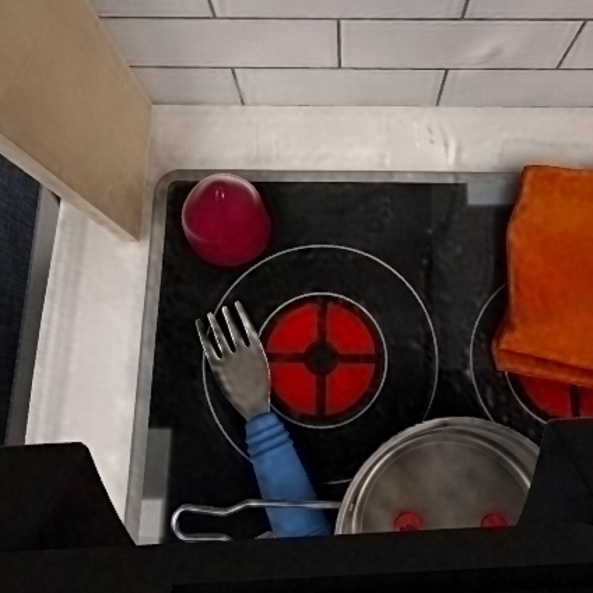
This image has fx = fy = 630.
Input: Depth-wise, point (327, 157) or point (17, 45): which comes first?
A: point (327, 157) B: point (17, 45)
Output: B
Input: Give me the depth of the blue handled fork at pixel (241, 378).
A: 120cm B: 59cm C: 29cm
Output: C
Input: I want to know how far point (221, 231) is from the camera.
A: 41cm B: 27cm C: 62cm
Output: B
Input: Between the blue handled fork at pixel (241, 378) and point (69, 0), how far is it?
A: 76cm B: 17cm C: 28cm D: 46cm
Output: B
